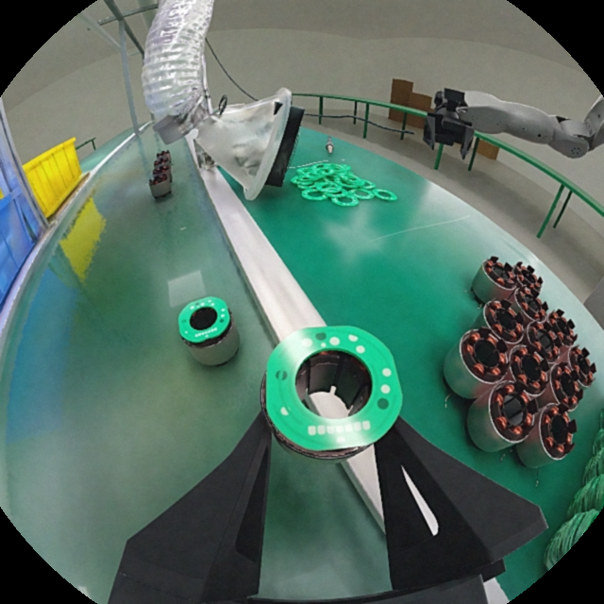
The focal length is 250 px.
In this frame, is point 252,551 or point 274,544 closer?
point 252,551

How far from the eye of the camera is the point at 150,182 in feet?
1.329

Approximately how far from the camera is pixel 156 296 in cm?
25.2

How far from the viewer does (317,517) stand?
123 millimetres

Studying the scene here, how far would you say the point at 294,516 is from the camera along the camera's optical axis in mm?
123

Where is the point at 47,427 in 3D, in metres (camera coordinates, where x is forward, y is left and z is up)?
(0.136, 0.256, -0.126)

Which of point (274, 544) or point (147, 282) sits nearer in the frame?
point (274, 544)

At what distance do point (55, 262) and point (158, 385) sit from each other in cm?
39.9

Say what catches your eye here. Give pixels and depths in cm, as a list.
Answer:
- green ring circuit board (320, 434): 6.1 cm
- finished stator (207, 315): 19.6 cm
- bare stator (478, 347): 15.6 cm

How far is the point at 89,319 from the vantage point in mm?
228

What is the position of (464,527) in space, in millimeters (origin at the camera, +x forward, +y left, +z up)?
(29, -33, -46)

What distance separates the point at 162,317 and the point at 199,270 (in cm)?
7.5

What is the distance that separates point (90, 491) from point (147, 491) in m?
0.063

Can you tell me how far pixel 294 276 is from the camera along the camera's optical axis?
0.795 ft

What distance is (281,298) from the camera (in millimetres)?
221

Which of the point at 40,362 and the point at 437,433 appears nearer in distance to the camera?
the point at 437,433

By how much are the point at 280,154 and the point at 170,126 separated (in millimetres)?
155

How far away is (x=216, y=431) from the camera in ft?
0.533
